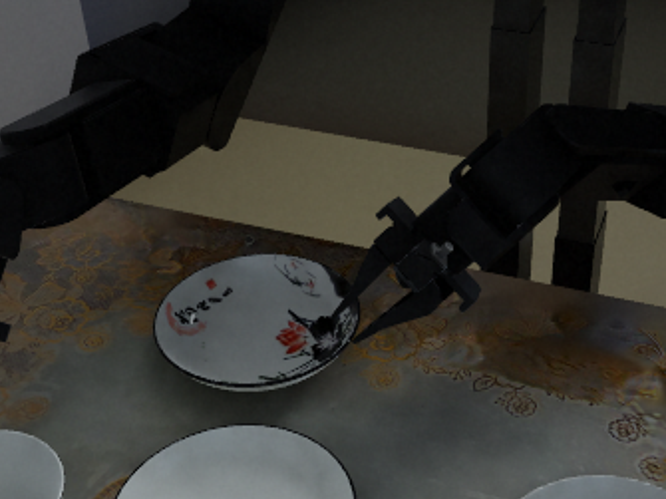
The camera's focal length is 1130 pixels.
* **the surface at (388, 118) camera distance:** 110.8 inches.
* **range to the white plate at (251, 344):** 40.3 inches.
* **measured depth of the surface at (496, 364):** 39.1 inches.
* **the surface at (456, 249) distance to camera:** 33.8 inches.
